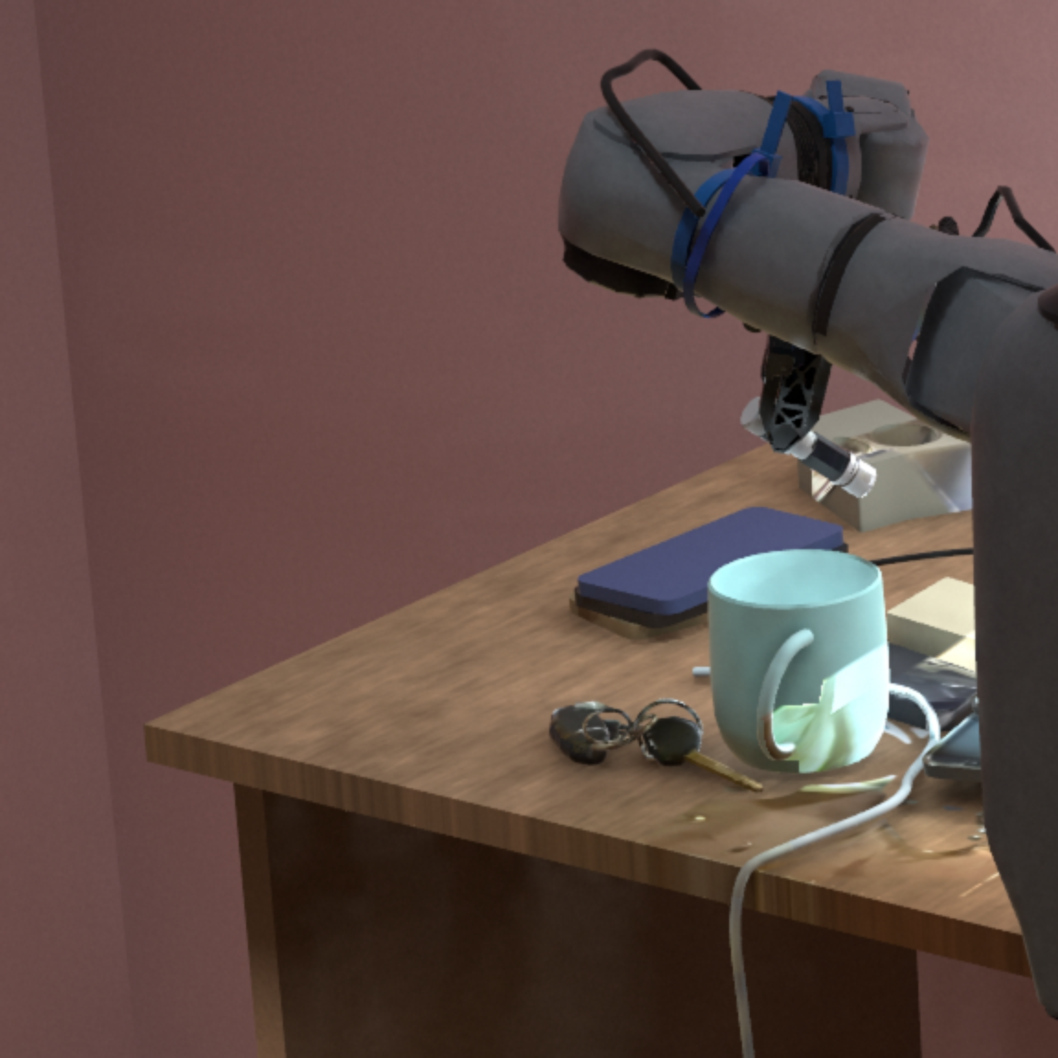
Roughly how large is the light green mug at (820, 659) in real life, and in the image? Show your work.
Actual span ≈ 8.6 cm
Opposite edges: (709, 663), (888, 658)
Apparent span = √((888 − 709)² + (663 − 658)²) = 179 px
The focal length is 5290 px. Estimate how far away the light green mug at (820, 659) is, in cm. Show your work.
Distance = focal length × actual span / apparent span = 5290 × 8.6 / 179 = 254.2 cm
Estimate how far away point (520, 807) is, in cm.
252.5
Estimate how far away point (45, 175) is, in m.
3.628
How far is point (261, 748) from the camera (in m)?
2.620
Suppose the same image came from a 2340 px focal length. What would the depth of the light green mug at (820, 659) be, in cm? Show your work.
Distance = focal length × actual span / apparent span = 2340 × 8.6 / 179 = 112.4 cm
